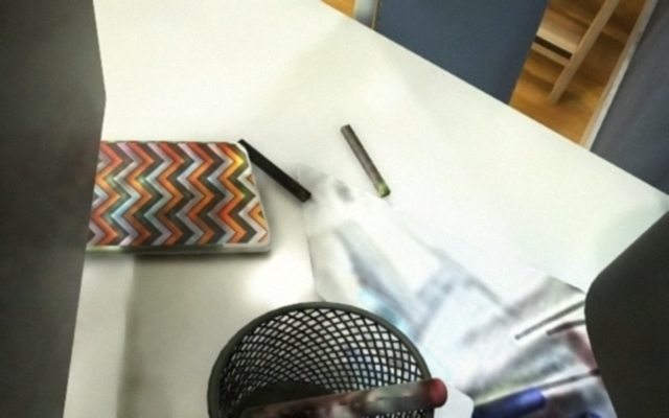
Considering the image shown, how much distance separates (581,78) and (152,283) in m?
1.498

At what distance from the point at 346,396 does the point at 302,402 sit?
30mm

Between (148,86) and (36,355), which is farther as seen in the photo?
(148,86)

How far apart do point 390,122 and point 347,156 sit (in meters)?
0.049

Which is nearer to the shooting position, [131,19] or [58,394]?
[58,394]

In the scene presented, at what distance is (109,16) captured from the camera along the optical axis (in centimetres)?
55.4

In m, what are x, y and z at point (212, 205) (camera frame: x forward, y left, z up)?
(0.471, 0.079, 0.002)

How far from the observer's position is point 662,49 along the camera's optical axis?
1.335 metres

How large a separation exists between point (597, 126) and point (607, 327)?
1322mm

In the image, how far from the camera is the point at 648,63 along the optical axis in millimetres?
1397

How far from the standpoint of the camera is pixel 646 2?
1.902 m

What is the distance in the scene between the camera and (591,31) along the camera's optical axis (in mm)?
1534

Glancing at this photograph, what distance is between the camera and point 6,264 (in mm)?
187

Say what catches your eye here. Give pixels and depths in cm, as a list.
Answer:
- ladder (570,49): 160.5 cm
- small grey stick (349,133): 53.1 cm
- mesh pen cup (227,401): 38.4 cm
- thin black pen (263,162): 50.2 cm

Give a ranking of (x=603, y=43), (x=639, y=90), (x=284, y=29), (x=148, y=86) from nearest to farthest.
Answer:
(x=148, y=86) < (x=284, y=29) < (x=639, y=90) < (x=603, y=43)

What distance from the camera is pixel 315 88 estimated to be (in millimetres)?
555

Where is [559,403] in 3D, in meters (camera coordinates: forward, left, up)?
(0.452, -0.140, -0.121)

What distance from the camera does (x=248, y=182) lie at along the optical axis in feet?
1.593
